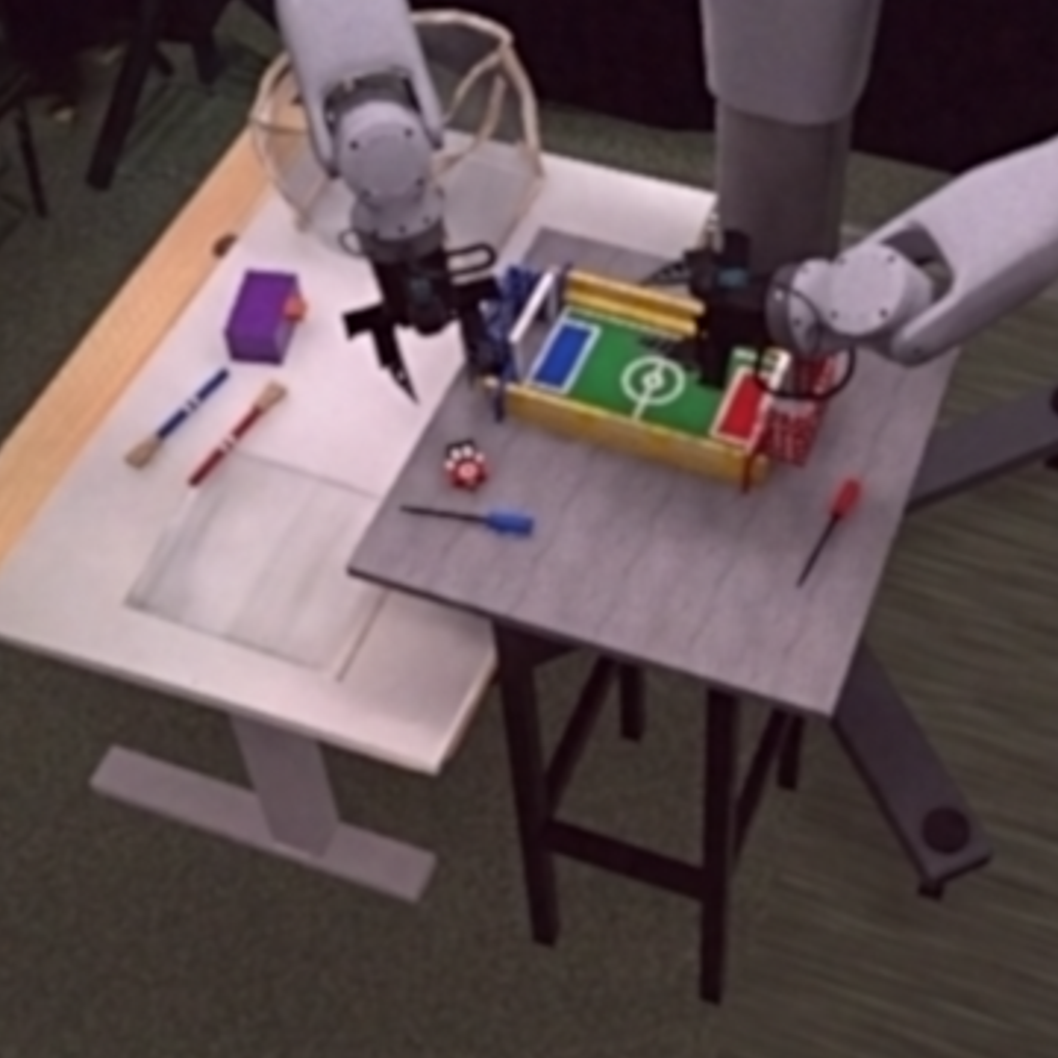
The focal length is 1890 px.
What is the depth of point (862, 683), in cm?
231.3
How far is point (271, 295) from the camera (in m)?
2.044
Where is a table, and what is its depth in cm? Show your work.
Location: (742, 615)
Endpoints: (376, 513), (846, 678)
Size in the image = √((846 − 376)² + (678 − 513)²) = 498 px
Physical size ≈ 45.1 cm
Distance = focal length × physical size ÷ size in the image = 1890 × 45.1 ÷ 498 = 171.2 cm
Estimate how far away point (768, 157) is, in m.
1.915
